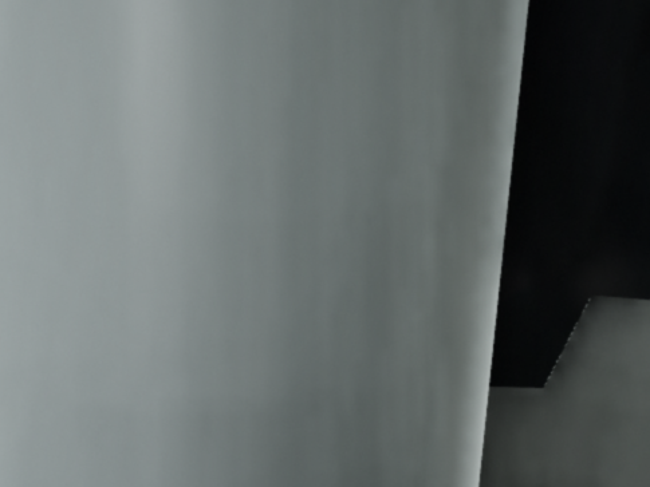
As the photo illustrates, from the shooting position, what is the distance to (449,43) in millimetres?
75

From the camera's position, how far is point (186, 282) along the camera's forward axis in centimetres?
7.6

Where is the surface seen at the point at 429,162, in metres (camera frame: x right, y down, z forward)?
(0.005, -0.004, 0.078)

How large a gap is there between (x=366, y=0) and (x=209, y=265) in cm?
1.6

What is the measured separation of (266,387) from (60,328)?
0.037 feet

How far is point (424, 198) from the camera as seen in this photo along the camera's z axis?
0.08 m

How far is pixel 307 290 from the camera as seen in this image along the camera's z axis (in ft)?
0.26

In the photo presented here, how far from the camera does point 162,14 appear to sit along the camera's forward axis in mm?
69

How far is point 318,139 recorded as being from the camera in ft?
0.24

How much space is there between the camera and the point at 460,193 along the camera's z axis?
0.266 ft

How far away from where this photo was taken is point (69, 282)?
0.255ft

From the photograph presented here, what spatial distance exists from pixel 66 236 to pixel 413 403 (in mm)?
23

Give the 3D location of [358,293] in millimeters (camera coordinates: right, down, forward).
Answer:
(2, 3, 79)

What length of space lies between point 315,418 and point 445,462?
13 millimetres

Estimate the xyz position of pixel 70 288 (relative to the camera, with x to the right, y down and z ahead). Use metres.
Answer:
(-0.013, 0.002, 0.078)

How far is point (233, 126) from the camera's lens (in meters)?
0.07

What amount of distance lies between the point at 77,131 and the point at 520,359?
0.06m

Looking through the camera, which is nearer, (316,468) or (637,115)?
(316,468)
